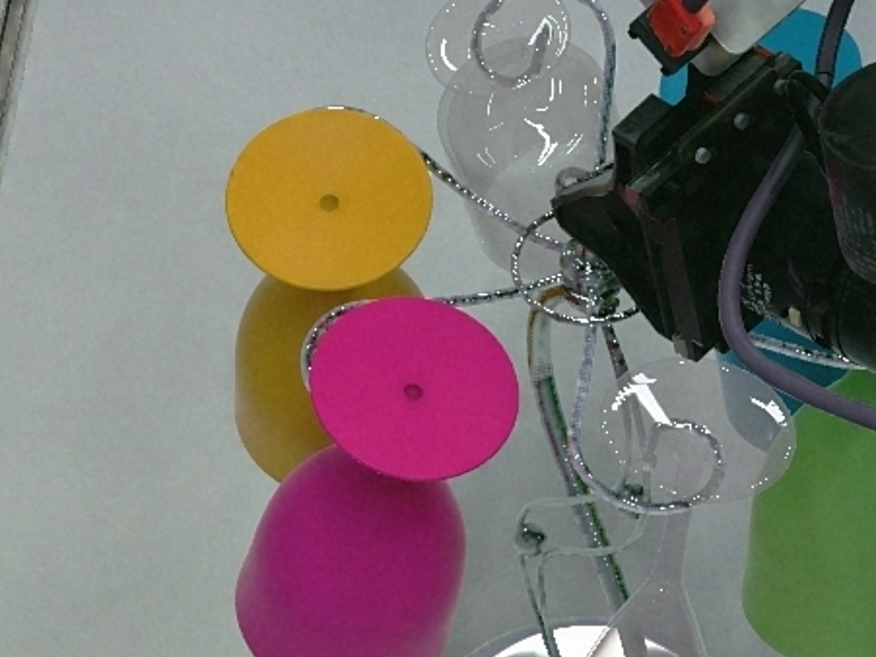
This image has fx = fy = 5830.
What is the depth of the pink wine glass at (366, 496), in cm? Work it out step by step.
True size ≈ 6.8 cm
Opposite edges: (291, 471), (465, 529)
Size in pixels = √((465 - 291)² + (529 - 471)²) = 183 px
Distance from the camera = focal length · true size / size in pixels = 5830 · 6.8 / 183 = 216.6 cm
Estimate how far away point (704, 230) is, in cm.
200.9
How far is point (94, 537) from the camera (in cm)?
250.5
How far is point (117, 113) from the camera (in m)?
2.636
